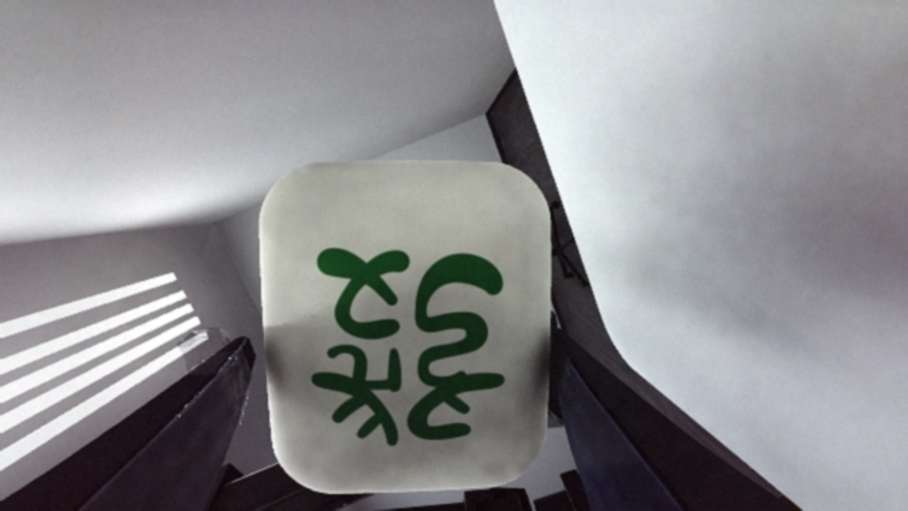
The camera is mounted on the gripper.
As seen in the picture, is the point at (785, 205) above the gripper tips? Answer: yes
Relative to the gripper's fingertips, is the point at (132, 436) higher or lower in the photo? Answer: lower
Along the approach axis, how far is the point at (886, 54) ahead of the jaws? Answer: 3.3 centimetres
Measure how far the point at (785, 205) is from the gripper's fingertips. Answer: 16.7 centimetres
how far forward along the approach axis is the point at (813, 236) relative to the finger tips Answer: 4.1 centimetres
